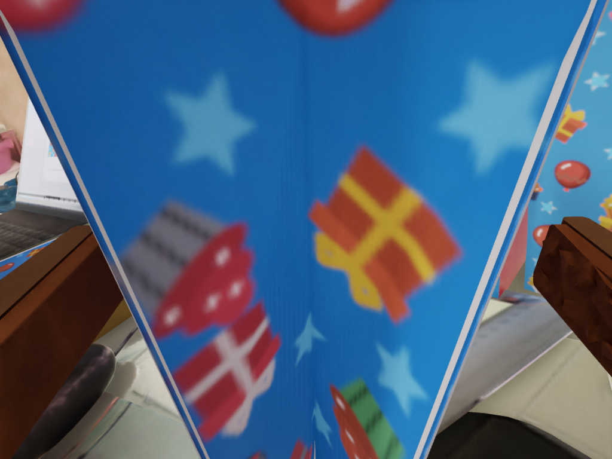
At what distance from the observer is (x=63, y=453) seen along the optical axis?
203mm

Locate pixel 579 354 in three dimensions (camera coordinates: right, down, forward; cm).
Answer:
(14.2, 6.5, 19.7)

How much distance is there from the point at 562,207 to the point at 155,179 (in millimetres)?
240

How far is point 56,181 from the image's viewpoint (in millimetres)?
482

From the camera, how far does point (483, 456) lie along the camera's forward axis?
15.8cm

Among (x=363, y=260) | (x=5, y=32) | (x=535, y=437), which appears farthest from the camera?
(x=535, y=437)

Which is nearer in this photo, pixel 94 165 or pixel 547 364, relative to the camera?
pixel 94 165

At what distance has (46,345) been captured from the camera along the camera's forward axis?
4.8 centimetres

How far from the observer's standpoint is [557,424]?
16.8cm

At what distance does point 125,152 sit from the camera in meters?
0.03

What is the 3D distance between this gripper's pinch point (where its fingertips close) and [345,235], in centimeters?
2.5

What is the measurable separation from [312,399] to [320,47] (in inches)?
2.12

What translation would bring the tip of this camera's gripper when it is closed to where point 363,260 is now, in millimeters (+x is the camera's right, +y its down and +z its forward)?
(3, -1, -25)

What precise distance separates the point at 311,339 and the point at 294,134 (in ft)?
0.11

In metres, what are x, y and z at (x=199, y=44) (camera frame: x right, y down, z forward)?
(-0.008, -0.014, 0.028)

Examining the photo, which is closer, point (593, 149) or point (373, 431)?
point (373, 431)

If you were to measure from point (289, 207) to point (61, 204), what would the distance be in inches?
20.79

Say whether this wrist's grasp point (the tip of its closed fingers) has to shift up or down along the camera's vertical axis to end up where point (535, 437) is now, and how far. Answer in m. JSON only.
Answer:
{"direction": "down", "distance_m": 0.083}

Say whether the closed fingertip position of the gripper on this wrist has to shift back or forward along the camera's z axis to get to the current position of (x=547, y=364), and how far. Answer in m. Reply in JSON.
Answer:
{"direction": "forward", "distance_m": 0.129}

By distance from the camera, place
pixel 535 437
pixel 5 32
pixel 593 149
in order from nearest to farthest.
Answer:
pixel 5 32 < pixel 535 437 < pixel 593 149

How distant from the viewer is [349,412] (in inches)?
2.05

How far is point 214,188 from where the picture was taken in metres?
0.03

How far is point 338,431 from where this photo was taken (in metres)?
0.06

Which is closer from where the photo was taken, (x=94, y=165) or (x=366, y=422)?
(x=94, y=165)

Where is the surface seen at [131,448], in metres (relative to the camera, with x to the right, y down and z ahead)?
(-0.091, 0.114, 0.197)

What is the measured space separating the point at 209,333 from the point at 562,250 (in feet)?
0.18
